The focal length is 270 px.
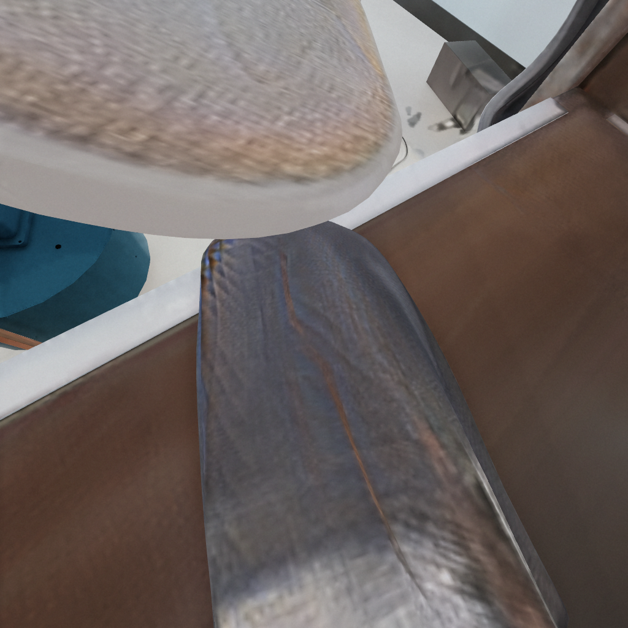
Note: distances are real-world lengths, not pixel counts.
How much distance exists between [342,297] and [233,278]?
5.4cm

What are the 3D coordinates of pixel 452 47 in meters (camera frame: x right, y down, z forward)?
(0.762, -1.469, 1.500)

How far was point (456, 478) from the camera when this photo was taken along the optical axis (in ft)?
0.25

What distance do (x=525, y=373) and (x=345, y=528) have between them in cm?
14.4

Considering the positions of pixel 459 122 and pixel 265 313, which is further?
pixel 459 122

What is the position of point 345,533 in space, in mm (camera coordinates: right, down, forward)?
(10, 68, 85)

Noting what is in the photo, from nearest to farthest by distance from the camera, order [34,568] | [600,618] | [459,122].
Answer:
[34,568], [600,618], [459,122]

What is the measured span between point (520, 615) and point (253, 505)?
0.258 ft

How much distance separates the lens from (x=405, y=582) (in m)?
0.08

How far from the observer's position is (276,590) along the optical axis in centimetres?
8.0

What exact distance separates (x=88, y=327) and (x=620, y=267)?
35.6 centimetres

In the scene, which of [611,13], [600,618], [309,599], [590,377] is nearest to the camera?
[309,599]

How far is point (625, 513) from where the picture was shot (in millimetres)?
142

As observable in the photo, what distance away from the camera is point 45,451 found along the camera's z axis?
11.5 centimetres

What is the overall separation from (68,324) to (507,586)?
97.2cm

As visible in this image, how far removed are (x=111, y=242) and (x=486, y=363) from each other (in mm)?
869

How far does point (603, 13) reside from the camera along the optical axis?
0.26 meters

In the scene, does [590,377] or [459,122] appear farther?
[459,122]

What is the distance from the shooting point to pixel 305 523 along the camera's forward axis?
86 millimetres

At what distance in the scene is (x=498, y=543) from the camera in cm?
7.3

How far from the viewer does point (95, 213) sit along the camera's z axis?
3.2cm

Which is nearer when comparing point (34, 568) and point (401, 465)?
point (401, 465)

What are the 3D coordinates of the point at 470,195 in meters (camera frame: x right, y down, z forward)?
(0.121, -0.092, 0.211)
